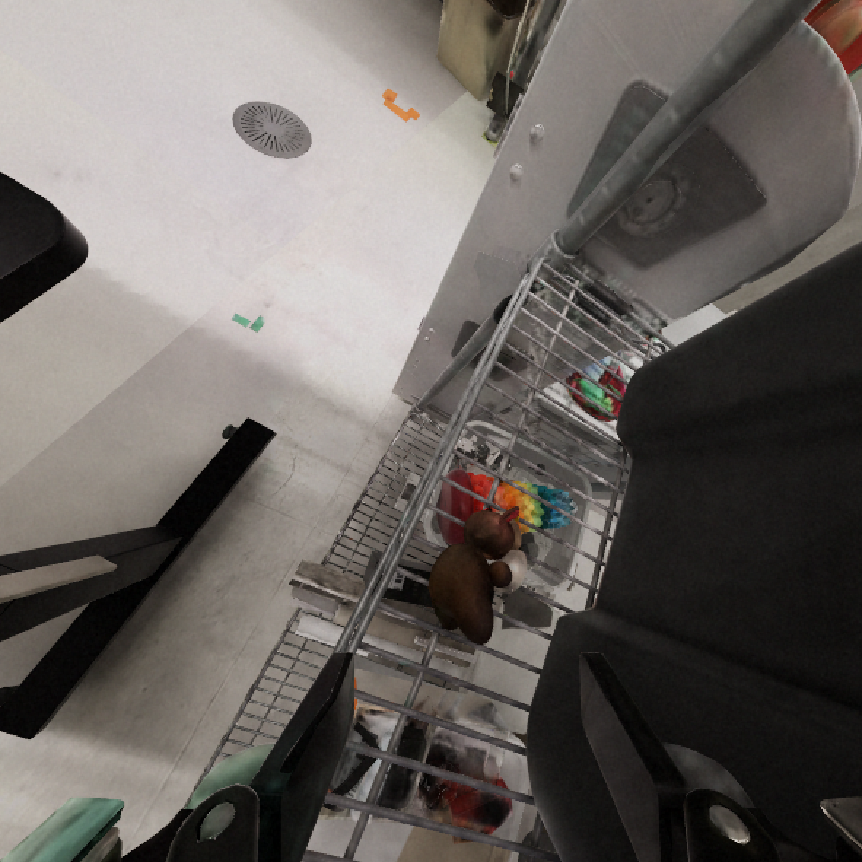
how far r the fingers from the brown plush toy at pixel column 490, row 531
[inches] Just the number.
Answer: 2.7
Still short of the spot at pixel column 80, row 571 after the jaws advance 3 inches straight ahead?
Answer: Yes.
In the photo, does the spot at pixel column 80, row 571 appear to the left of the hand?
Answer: Yes.
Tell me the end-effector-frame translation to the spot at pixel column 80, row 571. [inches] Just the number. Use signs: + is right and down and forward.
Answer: (-11.3, 0.9, 5.0)
